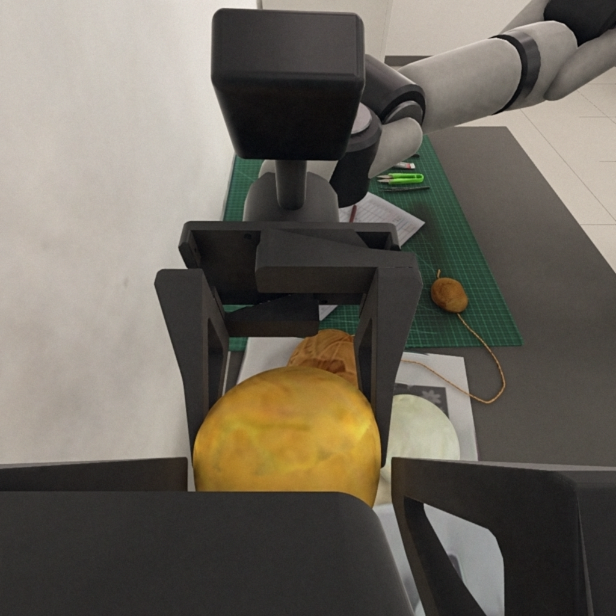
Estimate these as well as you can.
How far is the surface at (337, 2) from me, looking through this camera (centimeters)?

The camera is 114.7 cm from the surface at (337, 2).

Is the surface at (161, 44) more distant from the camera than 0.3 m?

yes

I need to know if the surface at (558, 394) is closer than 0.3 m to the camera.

no

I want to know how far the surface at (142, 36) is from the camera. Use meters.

I'd say 0.330 m.

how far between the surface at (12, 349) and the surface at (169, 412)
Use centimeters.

About 23.1 cm apart.

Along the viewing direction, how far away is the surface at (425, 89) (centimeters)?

It's about 25.2 cm away.

